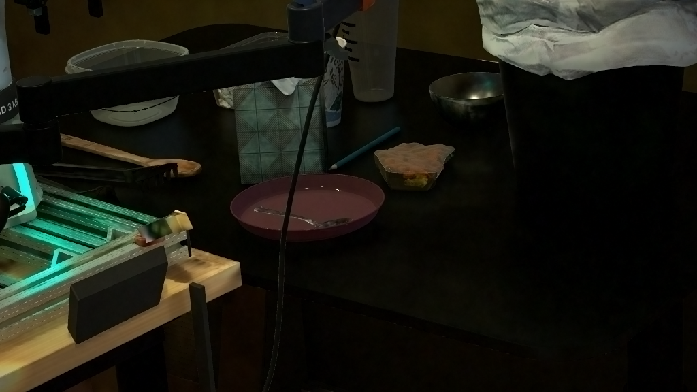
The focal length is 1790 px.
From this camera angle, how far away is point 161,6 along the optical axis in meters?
3.141

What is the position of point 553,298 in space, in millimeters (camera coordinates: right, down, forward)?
(219, 109, 1910)

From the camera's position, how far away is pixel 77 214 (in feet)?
6.539

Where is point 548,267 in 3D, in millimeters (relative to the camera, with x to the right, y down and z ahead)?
(222, 80, 1986)

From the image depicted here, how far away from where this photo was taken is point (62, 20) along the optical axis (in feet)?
10.883

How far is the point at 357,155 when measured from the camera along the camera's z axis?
7.750 ft

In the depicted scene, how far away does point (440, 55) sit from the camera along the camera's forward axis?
2.770 m

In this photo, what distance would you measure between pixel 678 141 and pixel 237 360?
107.5 centimetres

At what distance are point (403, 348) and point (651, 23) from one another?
3.882ft

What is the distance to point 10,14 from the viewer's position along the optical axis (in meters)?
3.405

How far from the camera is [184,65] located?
4.743ft

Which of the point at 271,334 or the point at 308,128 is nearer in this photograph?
the point at 308,128

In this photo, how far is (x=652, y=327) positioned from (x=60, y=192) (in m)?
0.725

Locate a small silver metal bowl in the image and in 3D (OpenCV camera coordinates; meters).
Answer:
[463, 99], at (0.152, -0.128, 2.368)

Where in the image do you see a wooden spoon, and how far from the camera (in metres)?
(184, 166), 2.345 metres

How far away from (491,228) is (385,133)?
14.24 inches

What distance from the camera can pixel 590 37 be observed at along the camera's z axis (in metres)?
1.982

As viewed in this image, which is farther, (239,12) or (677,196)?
(239,12)

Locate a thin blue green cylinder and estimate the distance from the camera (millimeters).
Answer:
[350,156], 2349 millimeters

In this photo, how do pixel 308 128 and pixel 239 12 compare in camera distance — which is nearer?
pixel 308 128
